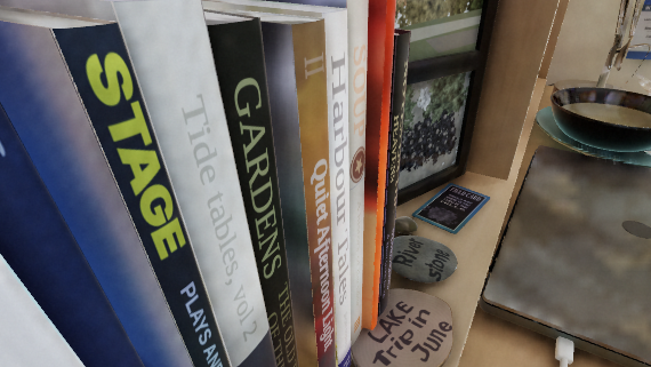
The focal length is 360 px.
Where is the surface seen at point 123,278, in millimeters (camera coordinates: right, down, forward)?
(-50, 26, 99)

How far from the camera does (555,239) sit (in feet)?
1.05

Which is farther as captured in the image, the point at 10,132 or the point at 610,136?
the point at 610,136

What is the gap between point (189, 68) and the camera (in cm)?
8.6

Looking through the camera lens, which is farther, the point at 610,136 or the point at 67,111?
the point at 610,136

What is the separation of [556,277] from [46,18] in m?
0.34

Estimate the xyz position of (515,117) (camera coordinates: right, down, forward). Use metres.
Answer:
(0.225, -0.073, 0.396)

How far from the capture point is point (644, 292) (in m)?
0.26

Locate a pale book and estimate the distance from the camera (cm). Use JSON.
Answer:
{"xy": [213, 208], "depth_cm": 9.9}

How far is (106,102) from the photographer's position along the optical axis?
0.237ft

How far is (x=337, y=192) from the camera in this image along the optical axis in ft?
0.51

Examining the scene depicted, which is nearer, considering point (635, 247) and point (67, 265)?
point (67, 265)

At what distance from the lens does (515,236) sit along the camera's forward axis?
1.081ft

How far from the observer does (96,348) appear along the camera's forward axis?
0.09 metres

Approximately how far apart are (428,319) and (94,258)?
214 mm

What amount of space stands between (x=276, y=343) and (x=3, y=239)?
10.5 centimetres

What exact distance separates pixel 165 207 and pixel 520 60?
1.315 ft

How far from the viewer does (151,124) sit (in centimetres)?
8.2
